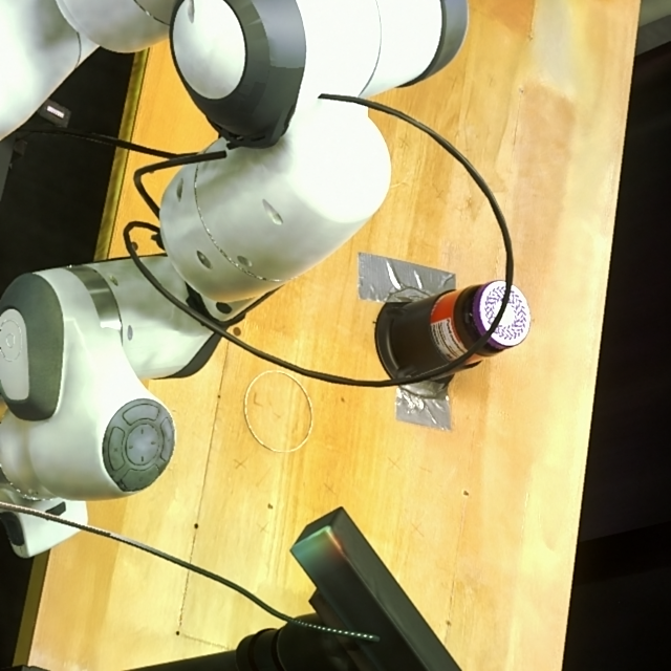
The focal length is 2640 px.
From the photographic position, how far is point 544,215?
9.112 feet

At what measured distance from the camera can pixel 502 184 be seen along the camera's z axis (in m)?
2.750

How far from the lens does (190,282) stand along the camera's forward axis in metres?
1.836

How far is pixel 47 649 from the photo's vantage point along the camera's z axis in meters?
2.302

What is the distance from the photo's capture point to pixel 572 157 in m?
2.821

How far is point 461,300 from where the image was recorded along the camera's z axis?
253.3 centimetres

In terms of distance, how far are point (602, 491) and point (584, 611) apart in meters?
0.165

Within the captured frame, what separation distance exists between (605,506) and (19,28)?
1.307 metres

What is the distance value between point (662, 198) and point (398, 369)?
0.737 m

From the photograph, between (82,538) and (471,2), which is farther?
(471,2)

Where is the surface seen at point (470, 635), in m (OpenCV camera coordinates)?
(0.132, 0.295, 2.593)

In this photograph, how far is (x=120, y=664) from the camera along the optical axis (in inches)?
92.24

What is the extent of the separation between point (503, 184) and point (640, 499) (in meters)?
0.444

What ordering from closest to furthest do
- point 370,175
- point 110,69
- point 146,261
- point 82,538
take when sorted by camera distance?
point 370,175 → point 146,261 → point 82,538 → point 110,69

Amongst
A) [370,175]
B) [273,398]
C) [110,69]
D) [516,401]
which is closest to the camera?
[370,175]

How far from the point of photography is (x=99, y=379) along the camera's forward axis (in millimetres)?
1963

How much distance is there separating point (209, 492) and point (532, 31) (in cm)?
68.8

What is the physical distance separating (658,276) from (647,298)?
0.099 feet

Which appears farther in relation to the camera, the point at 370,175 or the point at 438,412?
the point at 438,412

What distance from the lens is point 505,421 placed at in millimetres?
2682

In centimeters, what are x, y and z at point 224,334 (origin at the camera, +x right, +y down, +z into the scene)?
(-7.5, 0.0, 179.7)

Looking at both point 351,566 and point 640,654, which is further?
point 640,654

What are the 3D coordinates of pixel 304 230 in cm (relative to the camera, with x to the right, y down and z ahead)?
(-2.1, -7.0, 175.3)
